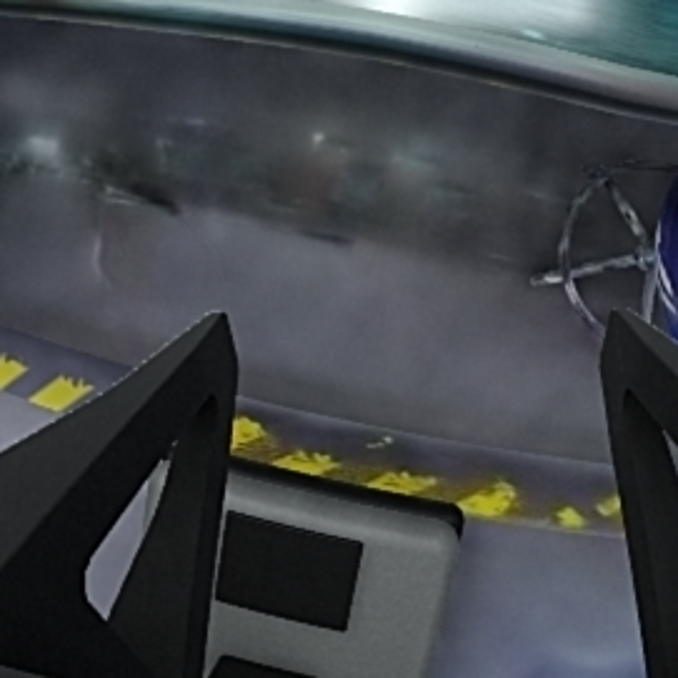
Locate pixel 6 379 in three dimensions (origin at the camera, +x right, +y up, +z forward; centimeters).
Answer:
(-64.3, -9.5, 119.6)

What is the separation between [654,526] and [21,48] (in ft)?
4.642

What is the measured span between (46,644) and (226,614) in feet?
3.255

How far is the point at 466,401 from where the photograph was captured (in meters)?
1.092

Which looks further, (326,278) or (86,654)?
(326,278)

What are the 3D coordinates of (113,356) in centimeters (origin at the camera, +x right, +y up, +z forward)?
(-40.4, -4.0, 116.5)

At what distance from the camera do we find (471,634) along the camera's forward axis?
1111 millimetres

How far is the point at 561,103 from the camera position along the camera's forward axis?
1047 millimetres

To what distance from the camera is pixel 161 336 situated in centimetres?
115.1

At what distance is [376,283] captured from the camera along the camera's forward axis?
1101mm

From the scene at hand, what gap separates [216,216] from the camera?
3.705 feet

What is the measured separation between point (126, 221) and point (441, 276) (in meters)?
0.564

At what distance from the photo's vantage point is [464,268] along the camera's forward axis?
1082mm

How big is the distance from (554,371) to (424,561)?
0.386 metres

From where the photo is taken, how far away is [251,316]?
3.705ft

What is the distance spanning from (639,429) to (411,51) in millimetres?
307

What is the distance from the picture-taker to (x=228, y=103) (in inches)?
44.02

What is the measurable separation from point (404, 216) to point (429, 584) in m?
0.583

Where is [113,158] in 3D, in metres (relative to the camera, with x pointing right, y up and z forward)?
(-0.418, 0.315, 1.149)
